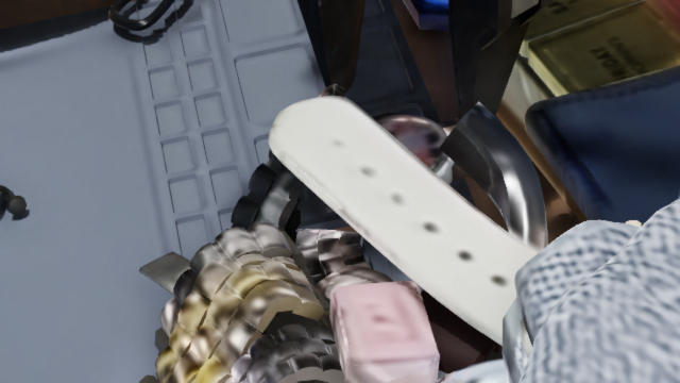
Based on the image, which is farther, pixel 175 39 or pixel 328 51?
pixel 175 39

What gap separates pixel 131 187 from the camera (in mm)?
396

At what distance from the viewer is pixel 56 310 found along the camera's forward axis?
1.213 feet

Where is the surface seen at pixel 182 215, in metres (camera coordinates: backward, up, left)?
(-0.388, -0.005, 0.036)

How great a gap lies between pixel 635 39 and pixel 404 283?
0.090 m

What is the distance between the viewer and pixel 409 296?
31.3 cm

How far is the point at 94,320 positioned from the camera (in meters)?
0.366

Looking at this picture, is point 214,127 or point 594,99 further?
point 214,127

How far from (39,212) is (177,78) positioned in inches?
2.11

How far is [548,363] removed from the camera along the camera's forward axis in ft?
0.730

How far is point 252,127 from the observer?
40.8 cm

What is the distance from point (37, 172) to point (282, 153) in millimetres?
108

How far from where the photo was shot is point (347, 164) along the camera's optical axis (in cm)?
31.7

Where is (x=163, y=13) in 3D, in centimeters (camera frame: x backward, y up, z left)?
(-43.6, 4.5, 4.5)

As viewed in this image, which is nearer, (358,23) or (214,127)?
(358,23)

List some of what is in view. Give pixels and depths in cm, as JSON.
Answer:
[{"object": "pink watch", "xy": [388, 328], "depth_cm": 30.6}, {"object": "white watch strap", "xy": [474, 287], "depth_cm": 31.0}]

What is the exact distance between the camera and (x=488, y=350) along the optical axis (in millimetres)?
312

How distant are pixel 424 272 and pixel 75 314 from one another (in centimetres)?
9.3
